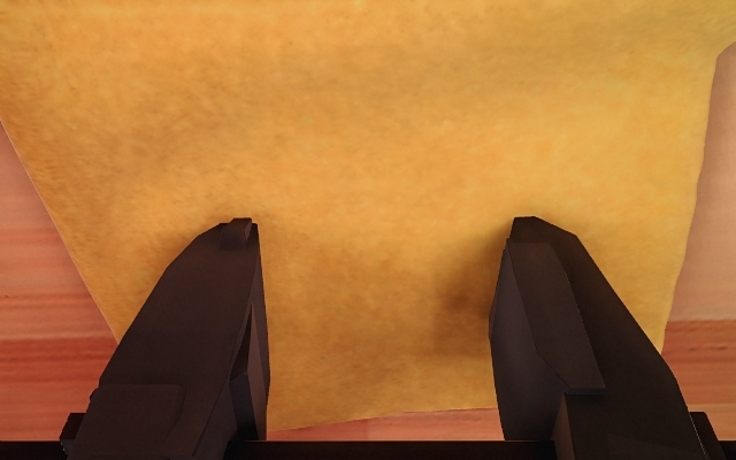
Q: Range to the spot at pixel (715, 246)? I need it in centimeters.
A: Around 13.2 cm.
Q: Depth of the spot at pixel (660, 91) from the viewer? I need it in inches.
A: The spot at pixel (660, 91) sits about 3.9 in away.
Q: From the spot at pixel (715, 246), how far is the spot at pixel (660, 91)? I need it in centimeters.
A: They're about 4.6 cm apart.
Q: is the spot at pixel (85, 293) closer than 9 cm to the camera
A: No
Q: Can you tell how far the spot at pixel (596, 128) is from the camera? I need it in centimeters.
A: That's 10.3 cm.
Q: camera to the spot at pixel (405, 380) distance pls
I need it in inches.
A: Somewhere near 5.5 in.
